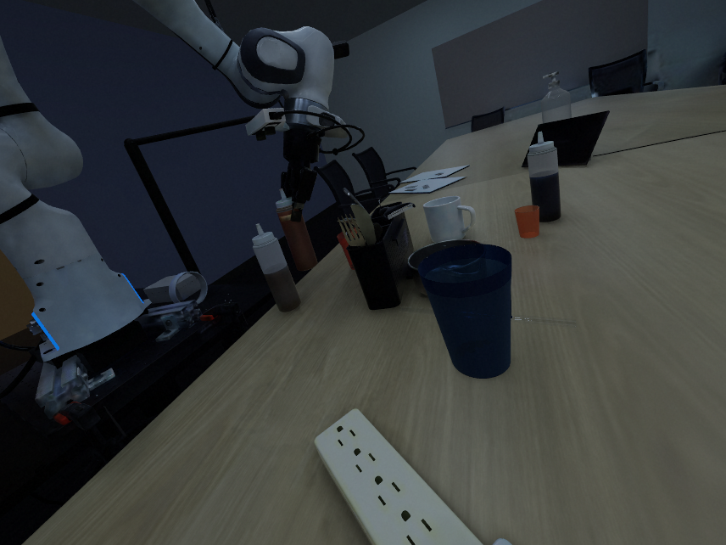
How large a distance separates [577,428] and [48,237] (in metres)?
0.73

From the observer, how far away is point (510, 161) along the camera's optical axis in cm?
131.9

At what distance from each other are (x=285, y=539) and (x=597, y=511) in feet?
0.69

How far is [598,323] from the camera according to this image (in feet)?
1.14

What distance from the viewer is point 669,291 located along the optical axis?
1.190 feet

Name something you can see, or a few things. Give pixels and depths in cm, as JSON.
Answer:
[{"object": "white mug", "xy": [440, 229], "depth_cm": 64.6}, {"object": "white capped sauce bottle", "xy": [544, 188], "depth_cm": 59.5}, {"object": "red brown sauce bottle", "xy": [306, 260], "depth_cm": 61.7}, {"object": "blue cup", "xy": [455, 289], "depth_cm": 26.5}, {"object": "cream power strip", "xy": [421, 530], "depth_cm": 19.4}]

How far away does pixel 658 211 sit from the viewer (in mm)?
541

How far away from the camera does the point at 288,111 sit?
441 mm

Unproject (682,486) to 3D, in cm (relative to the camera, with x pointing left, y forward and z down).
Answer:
(-19.3, 20.8, 12.9)

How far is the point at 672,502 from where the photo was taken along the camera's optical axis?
202 millimetres

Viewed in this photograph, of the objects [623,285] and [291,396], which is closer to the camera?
[291,396]

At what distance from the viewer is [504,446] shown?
0.830ft

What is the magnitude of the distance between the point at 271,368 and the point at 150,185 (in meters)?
0.72

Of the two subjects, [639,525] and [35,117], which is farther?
[35,117]

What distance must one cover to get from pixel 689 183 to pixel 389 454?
777mm

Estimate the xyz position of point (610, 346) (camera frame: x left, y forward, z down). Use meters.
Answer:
(-0.237, 0.315, 0.069)

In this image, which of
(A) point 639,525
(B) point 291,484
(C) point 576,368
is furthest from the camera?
(C) point 576,368

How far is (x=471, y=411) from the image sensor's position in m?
0.29
